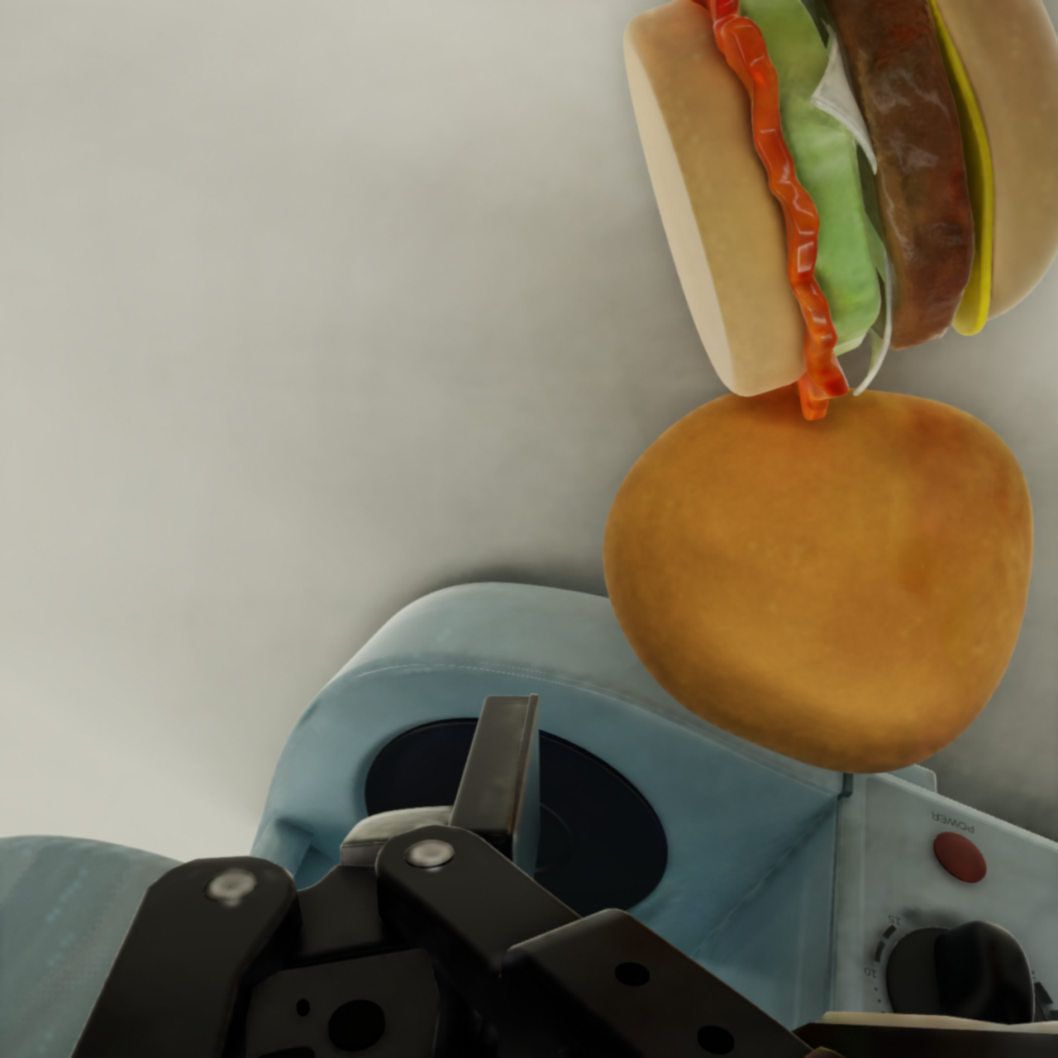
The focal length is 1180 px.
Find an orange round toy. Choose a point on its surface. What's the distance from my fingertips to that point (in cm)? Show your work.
Where the fingertips would meet: pixel (843, 727), depth ≈ 17.1 cm
Orange round toy: pixel (804, 650), depth ≈ 20.5 cm
Ahead = object depth - fingertip depth = 20.5 - 17.1 = 3.4 cm
Right of the fingertips ≈ 0.2 cm
Down from the fingertips ≈ -0.8 cm
Distance = sqrt(ahead^2 + right^2 + down^2) = sqrt(3.4^2 + 0.2^2 + (-0.8)^2) = 3.5 cm
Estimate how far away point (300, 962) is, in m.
0.109
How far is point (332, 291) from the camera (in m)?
0.285
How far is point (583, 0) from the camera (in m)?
0.233
